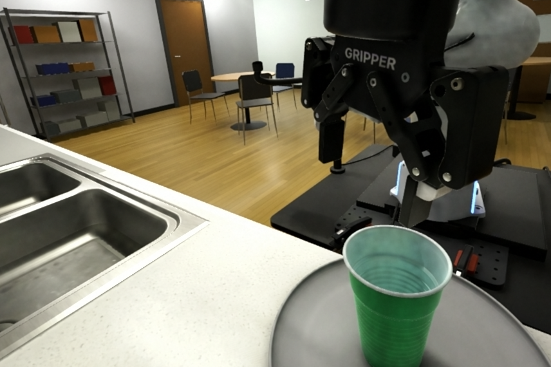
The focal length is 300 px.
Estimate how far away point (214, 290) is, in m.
0.406
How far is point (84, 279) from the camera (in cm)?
62.3
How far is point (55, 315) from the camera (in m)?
0.378
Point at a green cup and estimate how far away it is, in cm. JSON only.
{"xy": [387, 257], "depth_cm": 31.7}
